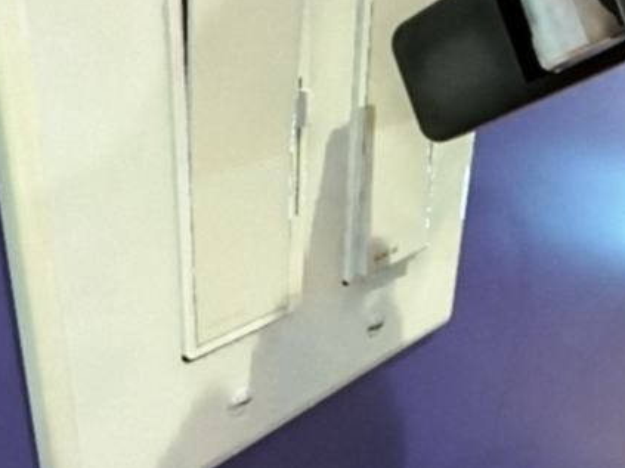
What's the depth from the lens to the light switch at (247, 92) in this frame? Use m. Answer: 0.114 meters
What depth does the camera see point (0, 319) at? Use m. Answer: 0.098 meters
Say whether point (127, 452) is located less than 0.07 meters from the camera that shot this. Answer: No
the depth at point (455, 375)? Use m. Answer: 0.228 meters
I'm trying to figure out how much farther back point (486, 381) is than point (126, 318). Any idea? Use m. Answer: 0.141 meters
